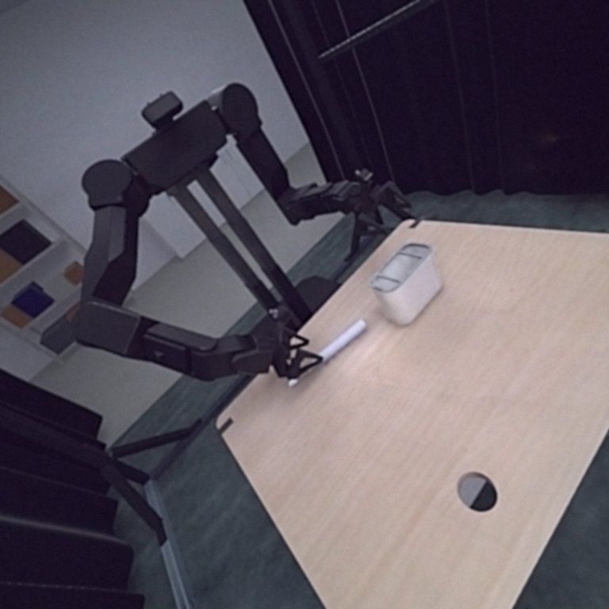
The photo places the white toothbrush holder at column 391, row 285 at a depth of 71.2 cm.
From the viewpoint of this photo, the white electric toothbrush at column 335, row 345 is 71.4 cm away.
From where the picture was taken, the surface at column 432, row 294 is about 69.2 cm away.
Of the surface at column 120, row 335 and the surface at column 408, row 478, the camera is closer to the surface at column 408, row 478.
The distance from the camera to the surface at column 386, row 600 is 39.7 cm.
